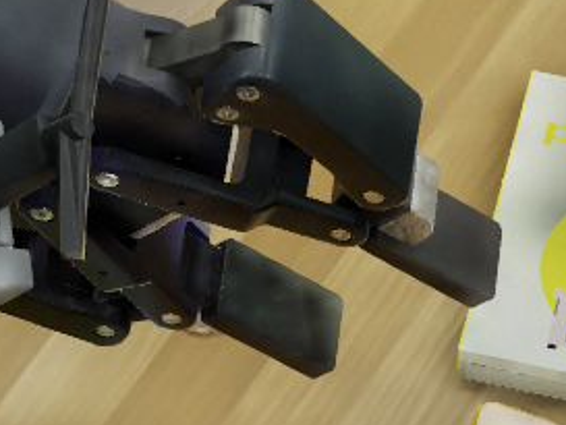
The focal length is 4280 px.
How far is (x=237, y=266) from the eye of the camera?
3.403ft

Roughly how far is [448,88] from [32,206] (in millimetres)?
249

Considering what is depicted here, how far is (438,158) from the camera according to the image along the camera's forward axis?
118.8 centimetres

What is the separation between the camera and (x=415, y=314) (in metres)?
1.155

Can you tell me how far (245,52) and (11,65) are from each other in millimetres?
51

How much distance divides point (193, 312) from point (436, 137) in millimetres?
186

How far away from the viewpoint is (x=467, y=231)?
3.305 ft

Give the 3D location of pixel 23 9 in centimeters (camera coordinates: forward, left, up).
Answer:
(93.3, 5.6, 4.4)

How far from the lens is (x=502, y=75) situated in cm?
120.8

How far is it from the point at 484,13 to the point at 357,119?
0.906ft

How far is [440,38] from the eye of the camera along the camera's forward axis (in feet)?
3.988

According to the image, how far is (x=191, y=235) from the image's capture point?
1034 mm

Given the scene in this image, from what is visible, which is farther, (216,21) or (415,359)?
(415,359)

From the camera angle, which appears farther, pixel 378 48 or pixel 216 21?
pixel 378 48

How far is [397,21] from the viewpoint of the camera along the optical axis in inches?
47.99

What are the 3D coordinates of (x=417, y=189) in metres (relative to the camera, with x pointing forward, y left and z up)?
(0.984, -0.031, 0.005)

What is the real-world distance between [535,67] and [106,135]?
0.272 m

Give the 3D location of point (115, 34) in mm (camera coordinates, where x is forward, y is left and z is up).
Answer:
(948, 37, 39)

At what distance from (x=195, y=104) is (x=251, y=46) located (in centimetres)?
2.8

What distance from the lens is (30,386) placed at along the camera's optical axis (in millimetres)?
1137
